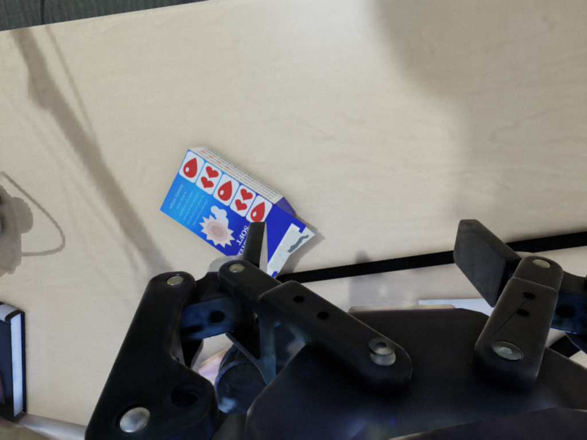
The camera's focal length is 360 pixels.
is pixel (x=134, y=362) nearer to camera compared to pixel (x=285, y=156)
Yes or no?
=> yes
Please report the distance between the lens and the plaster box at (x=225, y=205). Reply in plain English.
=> Around 33.9 cm.
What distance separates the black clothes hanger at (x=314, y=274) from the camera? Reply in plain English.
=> Somewhere near 36.6 cm.
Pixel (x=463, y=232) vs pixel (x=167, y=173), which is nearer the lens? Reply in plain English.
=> Pixel (x=463, y=232) is in front.
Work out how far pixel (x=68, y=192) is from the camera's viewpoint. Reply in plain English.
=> The camera is 42.5 cm from pixel (x=68, y=192).
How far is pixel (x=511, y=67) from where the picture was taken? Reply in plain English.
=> I'd estimate 27.8 cm.
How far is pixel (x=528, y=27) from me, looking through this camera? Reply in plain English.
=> Looks like 26.9 cm.
